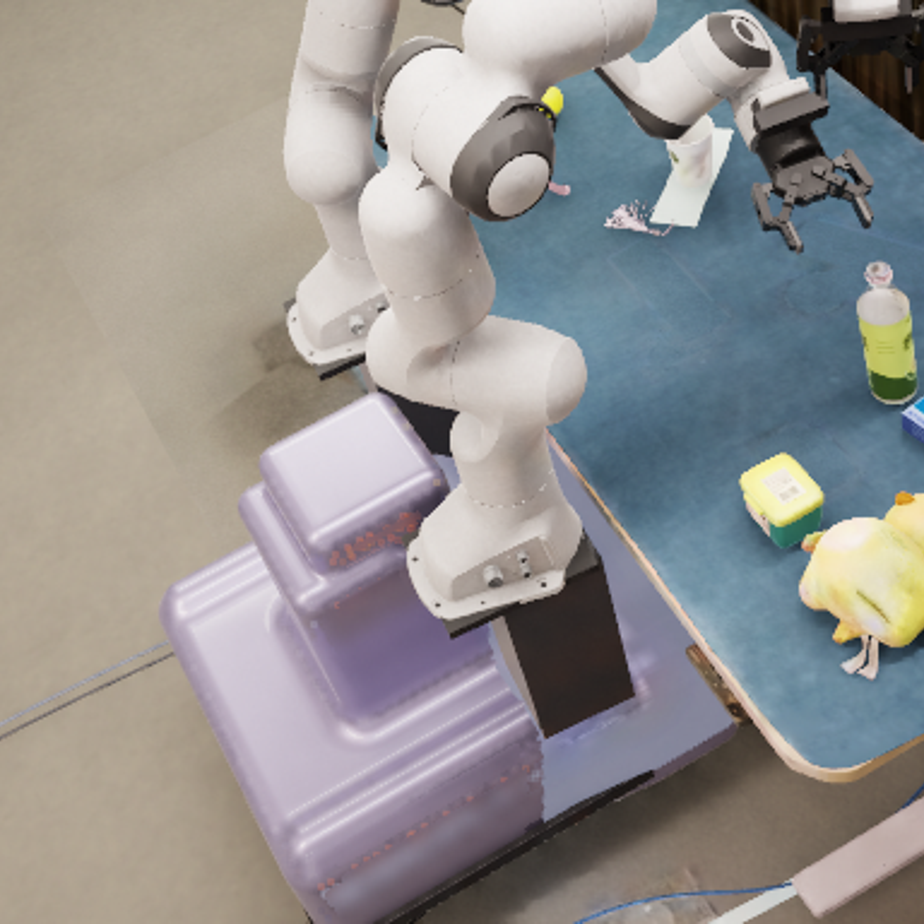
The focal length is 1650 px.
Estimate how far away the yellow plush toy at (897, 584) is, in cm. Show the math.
Physical size ≈ 14.2 cm
Edges: (858, 517), (922, 627)
Apparent size = √((922 − 858)² + (627 − 517)²) = 127 px
Distance from the camera = focal length × physical size ÷ apparent size = 1650 × 14.2 ÷ 127 = 184.5 cm
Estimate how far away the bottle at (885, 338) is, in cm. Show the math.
Physical size ≈ 5.6 cm
Edges: (864, 342), (911, 335)
Apparent size = √((911 − 864)² + (342 − 335)²) = 48 px
Distance from the camera = focal length × physical size ÷ apparent size = 1650 × 5.6 ÷ 48 = 192.5 cm
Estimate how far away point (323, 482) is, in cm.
217.5
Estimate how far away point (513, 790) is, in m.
2.345
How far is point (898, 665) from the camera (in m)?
1.862
